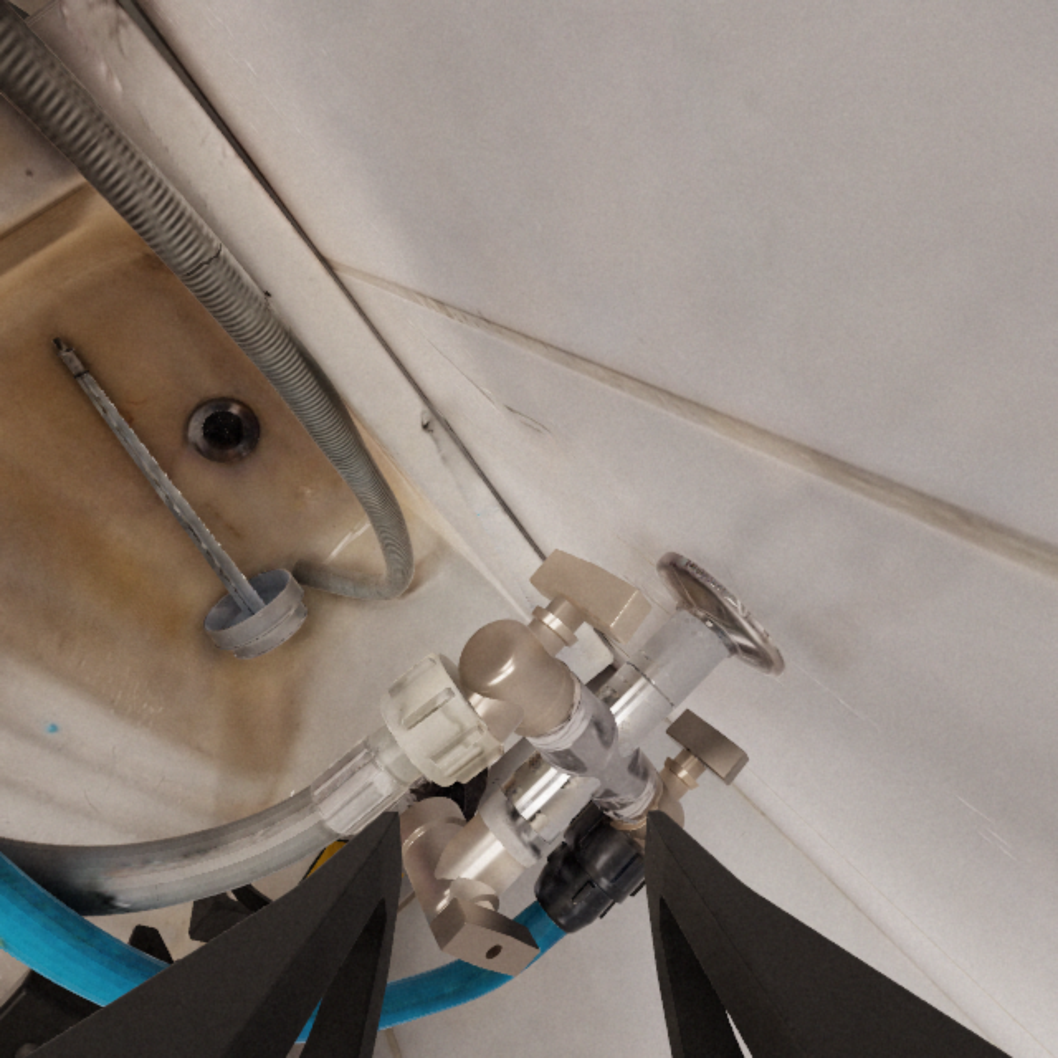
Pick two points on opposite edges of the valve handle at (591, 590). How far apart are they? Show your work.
Physical size ≈ 1.4 cm
Edges: (578, 613), (605, 570)
Apparent size = √((605 − 578)² + (613 − 570)²) = 51 px
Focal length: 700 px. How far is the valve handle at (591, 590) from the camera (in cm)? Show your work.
Distance = focal length × physical size ÷ apparent size = 700 × 1.4 ÷ 51 = 19.2 cm
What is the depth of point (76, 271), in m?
0.55
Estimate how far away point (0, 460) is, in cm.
56.3
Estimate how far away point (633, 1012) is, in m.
0.52
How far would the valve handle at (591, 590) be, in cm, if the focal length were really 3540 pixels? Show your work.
Distance = focal length × physical size ÷ apparent size = 3540 × 1.4 ÷ 51 = 97.2 cm
